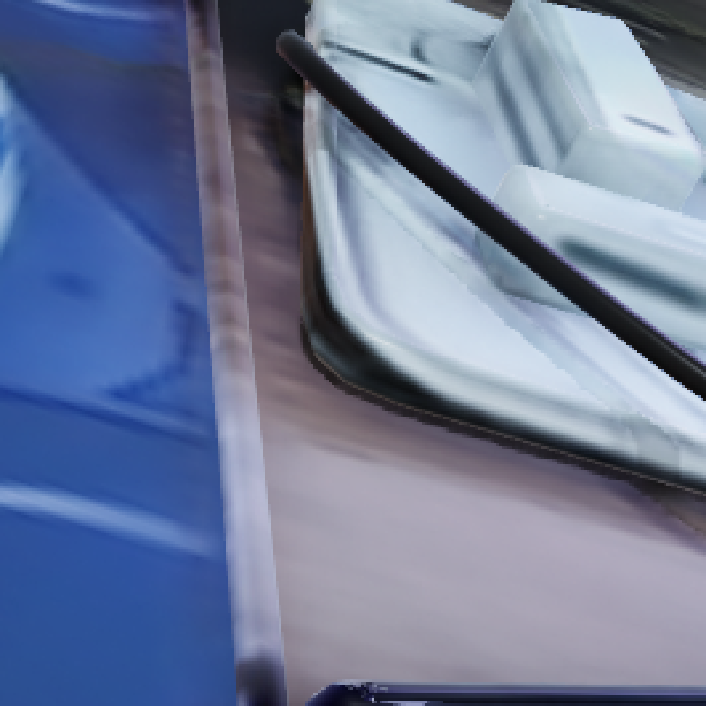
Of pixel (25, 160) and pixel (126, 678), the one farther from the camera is pixel (25, 160).
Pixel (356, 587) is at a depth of 21.0 cm.
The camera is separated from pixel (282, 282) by 25.5 cm.
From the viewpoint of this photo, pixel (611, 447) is 24.5 cm away.
